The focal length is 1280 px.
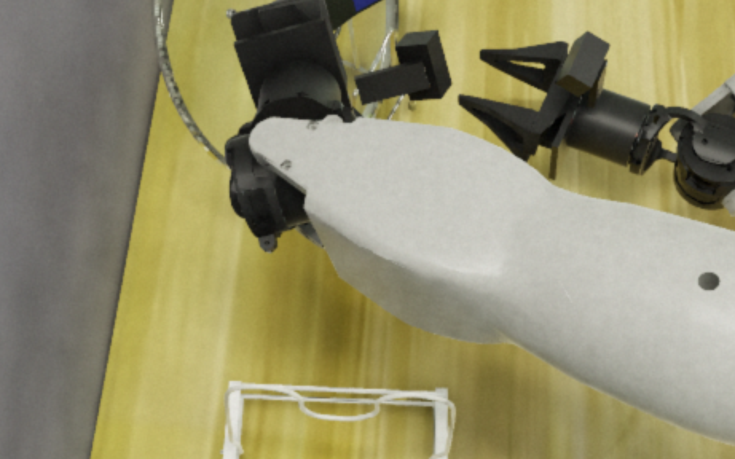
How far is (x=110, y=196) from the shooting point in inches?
43.04

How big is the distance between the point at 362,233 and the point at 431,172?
52 millimetres

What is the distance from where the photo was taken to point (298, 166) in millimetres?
735

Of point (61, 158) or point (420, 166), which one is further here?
point (61, 158)

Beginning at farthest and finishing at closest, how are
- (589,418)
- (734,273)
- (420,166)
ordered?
(589,418), (420,166), (734,273)

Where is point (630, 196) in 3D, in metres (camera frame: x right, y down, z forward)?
(0.245, -0.031, 1.200)

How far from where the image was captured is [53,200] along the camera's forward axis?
90.5 cm

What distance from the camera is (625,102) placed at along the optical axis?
1.075 m

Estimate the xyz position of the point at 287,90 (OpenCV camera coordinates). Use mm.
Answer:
(-52, -92, 838)

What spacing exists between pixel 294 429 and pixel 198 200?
0.793 ft

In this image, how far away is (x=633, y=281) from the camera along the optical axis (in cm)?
64.2

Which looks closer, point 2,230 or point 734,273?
point 734,273

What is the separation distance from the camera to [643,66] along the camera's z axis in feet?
4.158

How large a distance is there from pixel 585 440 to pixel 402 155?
460 millimetres

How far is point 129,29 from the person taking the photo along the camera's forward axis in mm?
1119

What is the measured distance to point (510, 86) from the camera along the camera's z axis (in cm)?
125.5

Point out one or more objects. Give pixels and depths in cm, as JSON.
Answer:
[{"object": "white wire rack", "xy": [233, 419], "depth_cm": 105.4}]

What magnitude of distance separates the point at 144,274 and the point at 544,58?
1.329ft
